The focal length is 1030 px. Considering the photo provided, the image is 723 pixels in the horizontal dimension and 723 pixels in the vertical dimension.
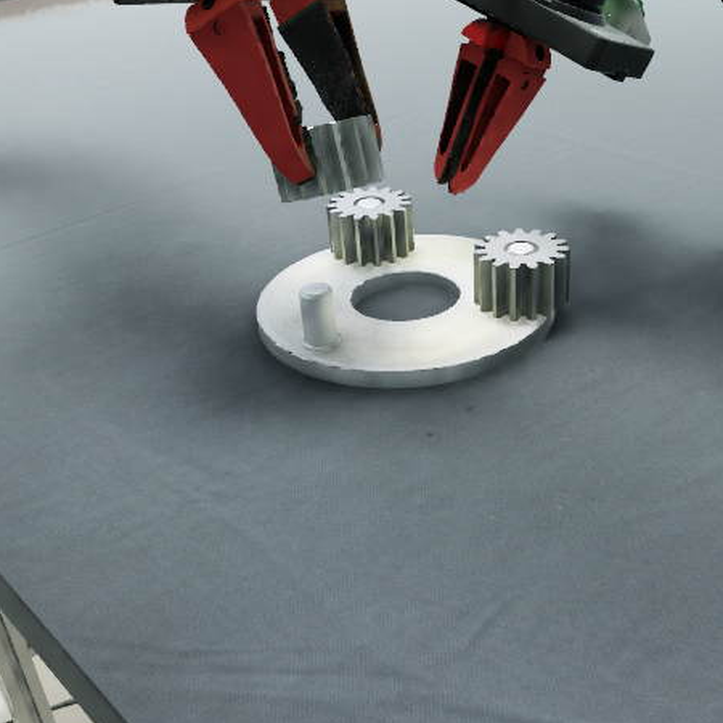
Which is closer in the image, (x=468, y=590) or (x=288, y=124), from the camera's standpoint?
(x=468, y=590)

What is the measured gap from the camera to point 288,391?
42.6 centimetres

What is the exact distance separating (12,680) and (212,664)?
1.033m

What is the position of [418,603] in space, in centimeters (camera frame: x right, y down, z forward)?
(1.8, 7.4, 31.2)

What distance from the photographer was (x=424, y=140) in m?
0.685

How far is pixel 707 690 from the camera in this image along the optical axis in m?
0.273

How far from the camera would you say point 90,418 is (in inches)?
16.54

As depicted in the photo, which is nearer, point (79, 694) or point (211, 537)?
point (79, 694)

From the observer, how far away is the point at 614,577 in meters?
0.314

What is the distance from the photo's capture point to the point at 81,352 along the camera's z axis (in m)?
0.469

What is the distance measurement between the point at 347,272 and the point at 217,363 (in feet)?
0.287

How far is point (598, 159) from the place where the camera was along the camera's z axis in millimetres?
630

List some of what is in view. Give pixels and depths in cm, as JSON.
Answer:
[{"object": "metal carrier plate", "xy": [320, 302], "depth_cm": 42.7}, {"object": "metal planetary gear", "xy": [344, 158], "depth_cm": 38.9}]

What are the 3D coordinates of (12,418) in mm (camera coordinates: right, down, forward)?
(-143, 24, 425)

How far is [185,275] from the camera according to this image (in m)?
0.532

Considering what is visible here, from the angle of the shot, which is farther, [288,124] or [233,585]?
[288,124]

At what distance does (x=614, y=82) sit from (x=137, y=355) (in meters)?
0.464

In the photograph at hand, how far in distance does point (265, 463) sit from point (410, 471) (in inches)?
2.16
